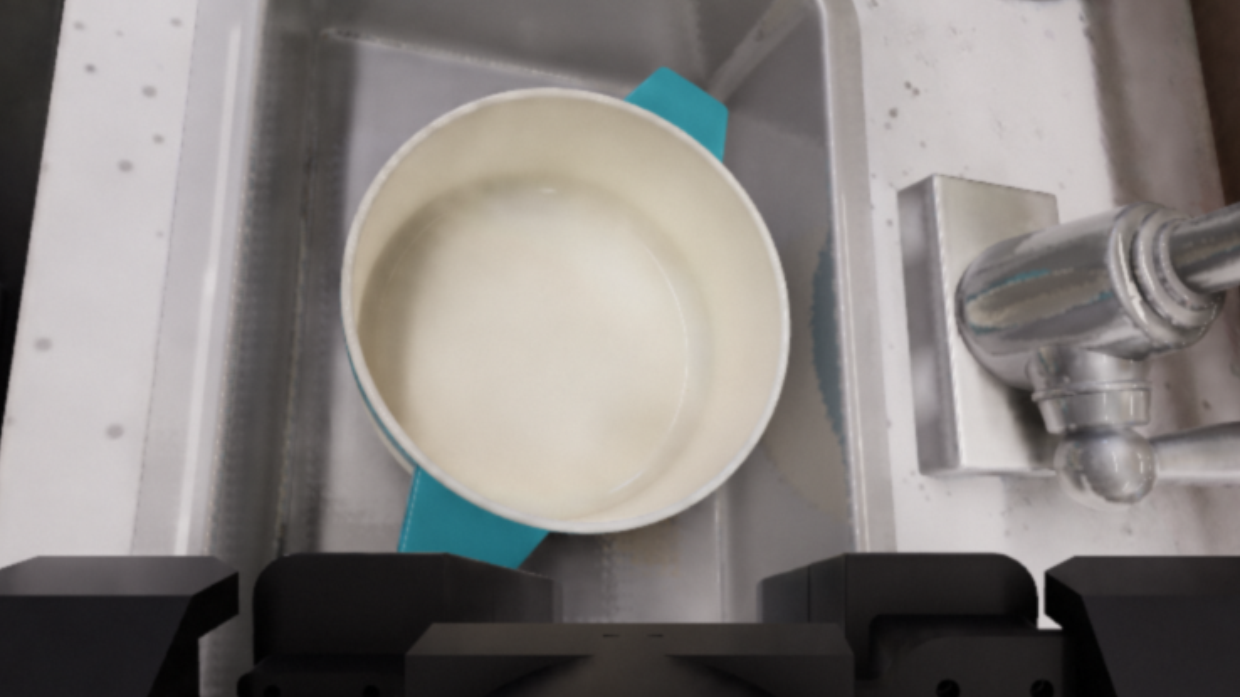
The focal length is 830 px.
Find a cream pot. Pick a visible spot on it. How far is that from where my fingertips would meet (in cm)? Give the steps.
Where the fingertips would meet: at (659, 599), depth ≈ 19.4 cm
Cream pot: at (620, 237), depth ≈ 29.5 cm
Forward = object depth - fingertip depth = 29.5 - 19.4 = 10.1 cm
Right of the fingertips ≈ -1.7 cm
Down from the fingertips ≈ -9.9 cm
Distance = √(forward² + right² + down²) = √(10.1² + (-1.7)² + (-9.9)²) = 14.2 cm
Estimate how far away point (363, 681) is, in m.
0.118
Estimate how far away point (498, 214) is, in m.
0.279
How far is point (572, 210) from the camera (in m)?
0.290
